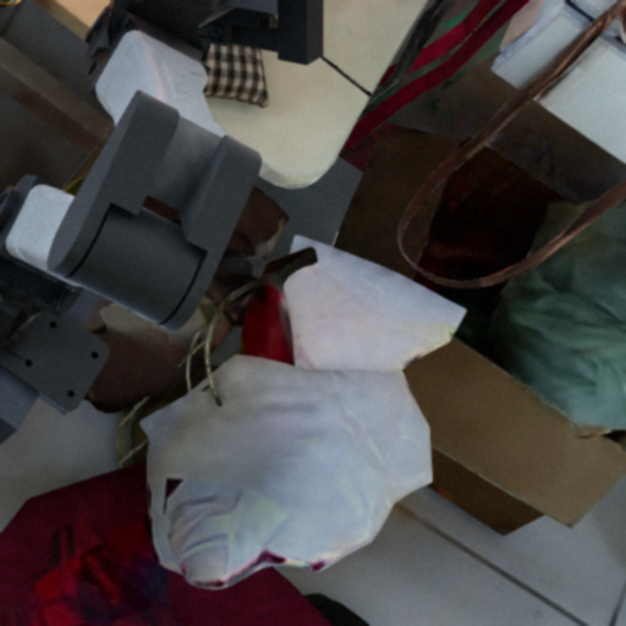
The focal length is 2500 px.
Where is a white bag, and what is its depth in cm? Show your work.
Location: (344, 443)
Opposite edges: (184, 577), (420, 285)
Apparent size = √((420 - 184)² + (577 - 285)²) = 375 px
Actual size ≈ 38.7 cm
Distance from the camera = focal length · actual size / apparent size = 2500 · 38.7 / 375 = 258.0 cm
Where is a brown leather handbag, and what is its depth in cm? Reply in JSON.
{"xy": [583, 220], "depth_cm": 234.1}
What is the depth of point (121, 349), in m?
2.536
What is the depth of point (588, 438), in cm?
262.4
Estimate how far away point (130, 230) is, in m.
1.546
